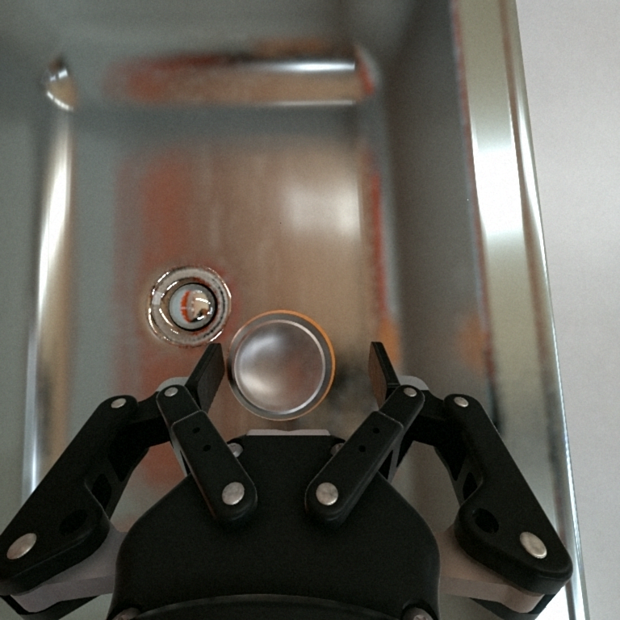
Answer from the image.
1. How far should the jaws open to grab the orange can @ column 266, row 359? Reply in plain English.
That'd be about 0.05 m.
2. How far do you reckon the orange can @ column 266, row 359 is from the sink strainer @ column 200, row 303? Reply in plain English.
They're about 0.13 m apart.
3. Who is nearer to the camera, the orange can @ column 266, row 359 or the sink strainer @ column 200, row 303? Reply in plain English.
The orange can is the nearer one.
